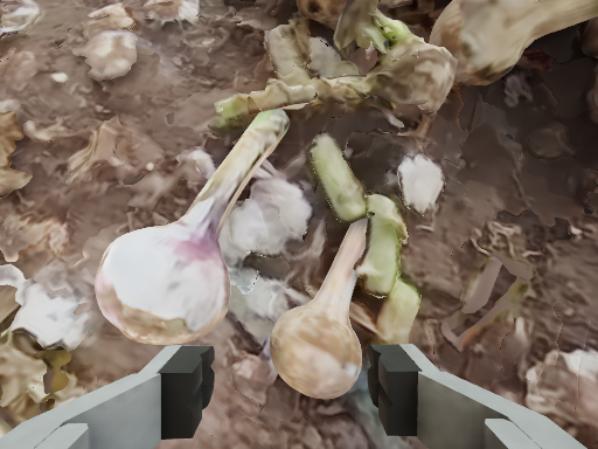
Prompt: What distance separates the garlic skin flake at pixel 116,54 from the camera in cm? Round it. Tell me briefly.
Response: Its depth is about 15 cm.

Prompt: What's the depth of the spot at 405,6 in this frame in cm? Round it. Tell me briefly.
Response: 14 cm, roughly.

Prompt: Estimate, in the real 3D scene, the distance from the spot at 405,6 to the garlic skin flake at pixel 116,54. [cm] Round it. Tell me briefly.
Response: Roughly 18 cm.

